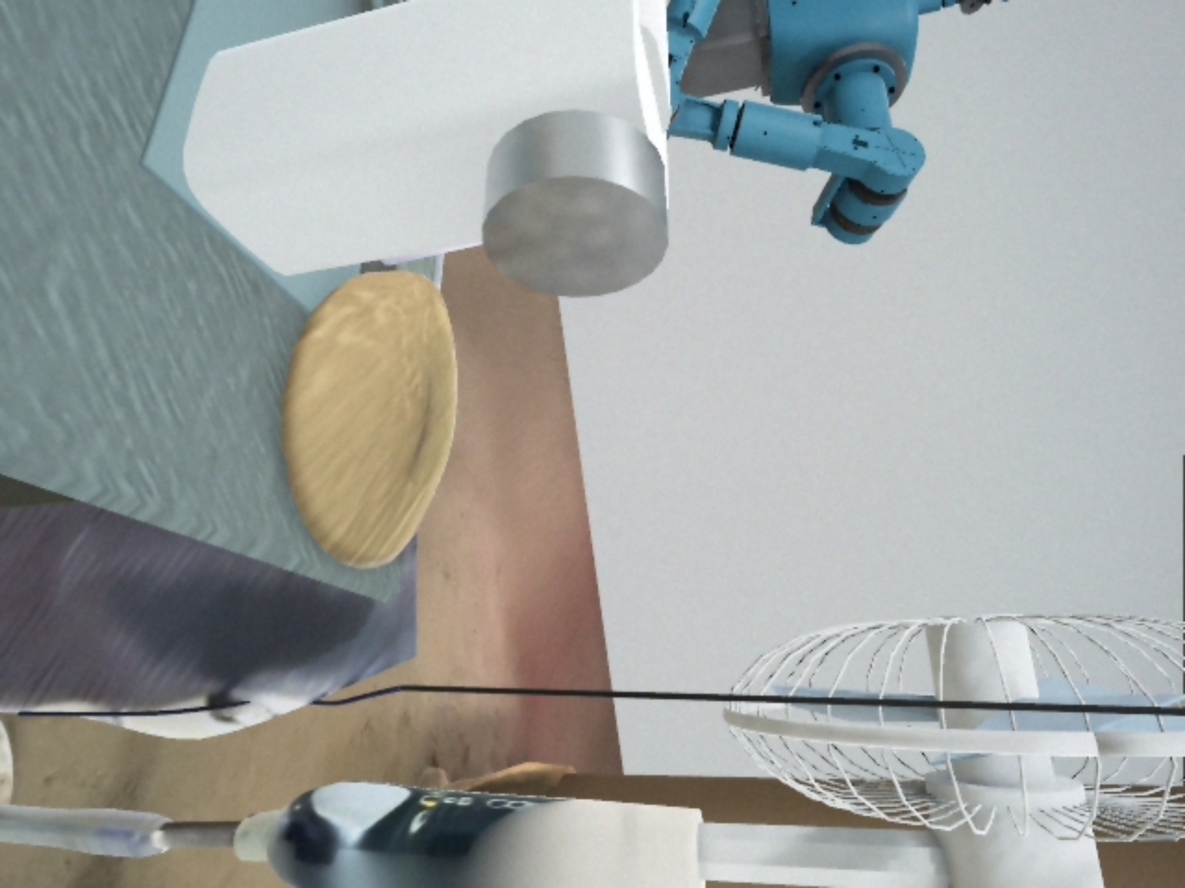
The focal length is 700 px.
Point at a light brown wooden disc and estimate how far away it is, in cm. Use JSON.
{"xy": [356, 446], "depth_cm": 45.7}
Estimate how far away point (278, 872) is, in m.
0.62
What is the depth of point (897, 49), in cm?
118.8
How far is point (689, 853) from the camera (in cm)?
55.3
